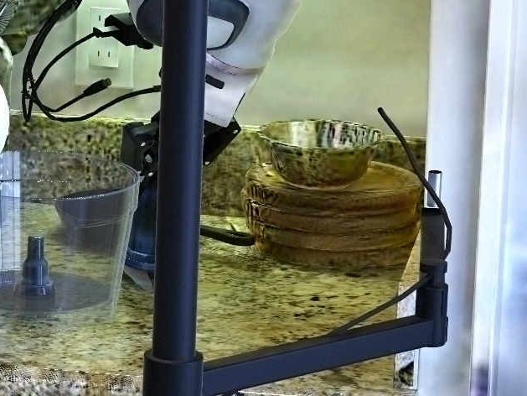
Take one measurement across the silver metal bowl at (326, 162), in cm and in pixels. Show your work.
Physical span: about 11.3 cm
Edge pixels: (267, 151), (372, 157)
Apparent span = sqrt((372 - 267)^2 + (157 - 151)^2) = 105 px
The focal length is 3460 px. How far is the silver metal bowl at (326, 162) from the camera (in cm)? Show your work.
Distance from the camera = focal length * physical span / apparent span = 3460 * 11.3 / 105 = 372.4 cm
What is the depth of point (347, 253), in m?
3.691
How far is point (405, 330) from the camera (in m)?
2.682
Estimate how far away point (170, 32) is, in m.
2.471
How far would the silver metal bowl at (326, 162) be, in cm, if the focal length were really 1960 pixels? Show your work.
Distance from the camera = focal length * physical span / apparent span = 1960 * 11.3 / 105 = 210.9 cm
